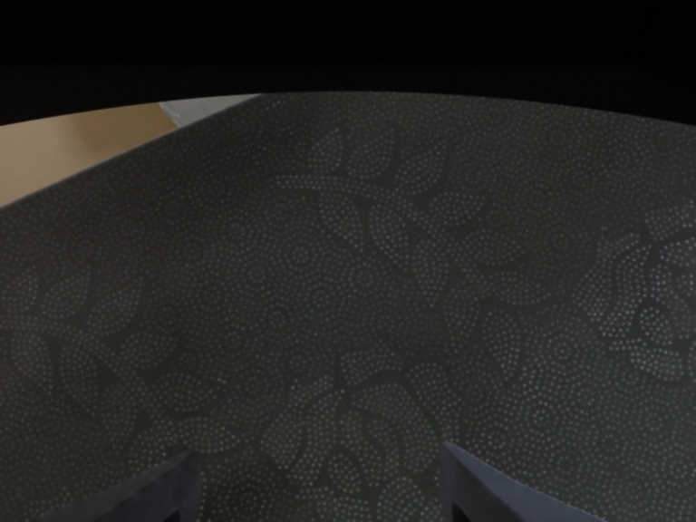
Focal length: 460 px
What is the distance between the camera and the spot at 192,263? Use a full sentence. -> Looking through the camera, the spot at 192,263 is about 22.9cm away.
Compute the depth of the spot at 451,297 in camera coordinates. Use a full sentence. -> The scene depth at the spot at 451,297 is 22.8cm.
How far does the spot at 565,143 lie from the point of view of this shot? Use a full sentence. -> The spot at 565,143 appears at a camera distance of 23.5cm.
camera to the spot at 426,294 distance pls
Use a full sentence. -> The range from the camera to the spot at 426,294 is 22.9cm.
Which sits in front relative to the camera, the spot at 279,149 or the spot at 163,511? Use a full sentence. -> The spot at 279,149 and the spot at 163,511 differ in depth, and the closer of them is the spot at 163,511.
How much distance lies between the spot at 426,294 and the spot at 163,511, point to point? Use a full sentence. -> The spot at 426,294 and the spot at 163,511 sit about 15.7cm from each other.
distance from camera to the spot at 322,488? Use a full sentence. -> The distance between the lens and the spot at 322,488 is 22.1cm.
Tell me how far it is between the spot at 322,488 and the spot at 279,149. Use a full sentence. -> Going straight from the spot at 322,488 to the spot at 279,149 covers 16.9cm.
